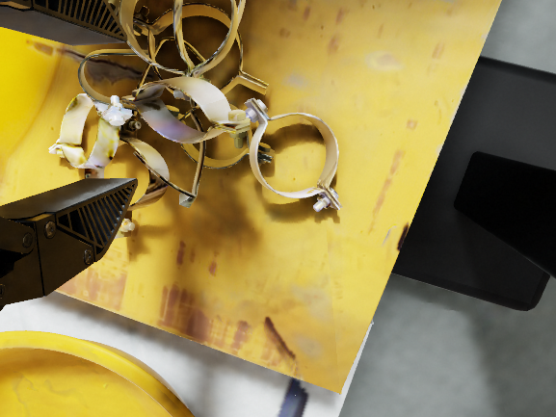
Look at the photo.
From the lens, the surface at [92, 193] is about 15.4 cm away.
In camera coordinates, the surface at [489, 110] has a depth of 97.0 cm.
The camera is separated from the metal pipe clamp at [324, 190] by 30.3 cm.
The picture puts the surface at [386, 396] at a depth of 141.1 cm.
